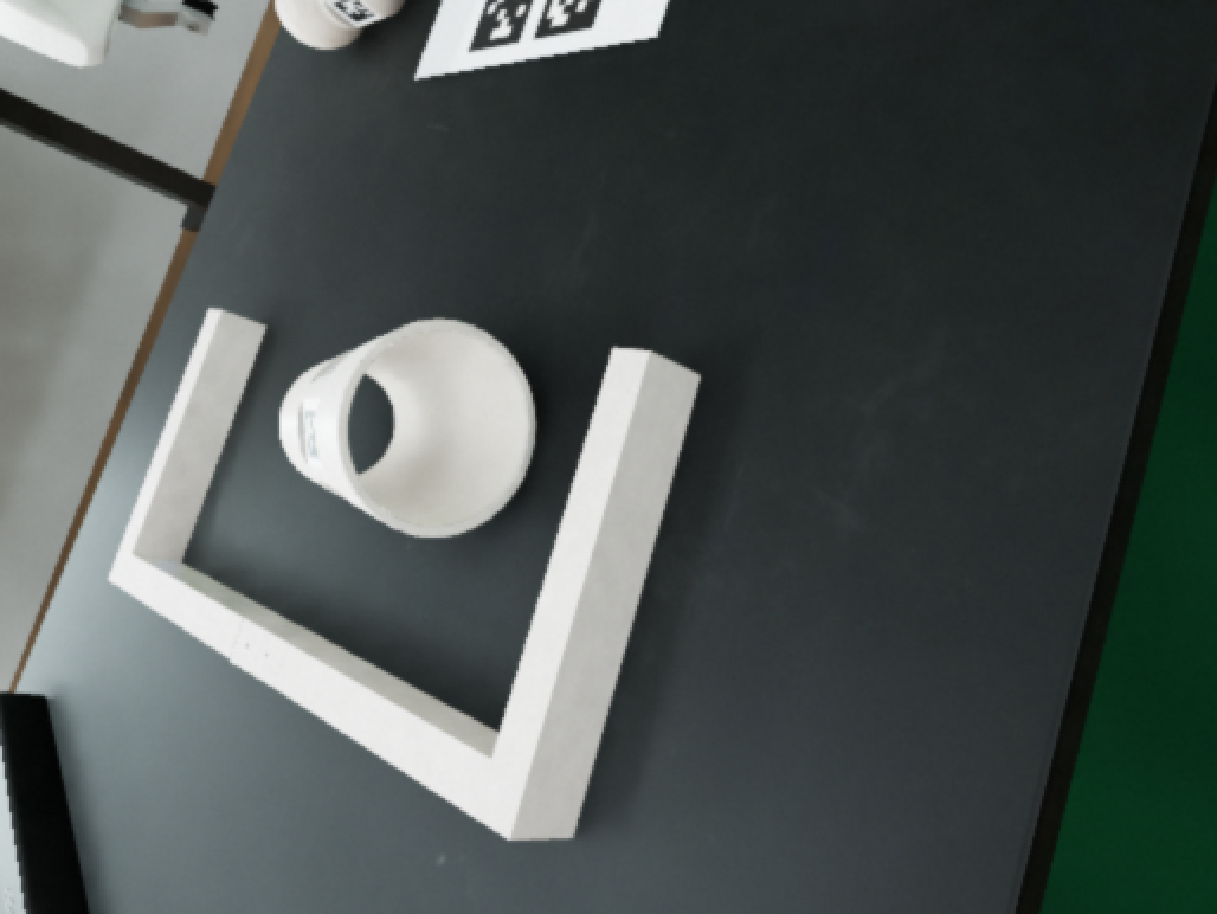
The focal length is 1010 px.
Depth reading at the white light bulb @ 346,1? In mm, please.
631
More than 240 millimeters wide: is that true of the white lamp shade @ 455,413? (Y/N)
N.
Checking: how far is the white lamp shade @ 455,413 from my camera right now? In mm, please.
459
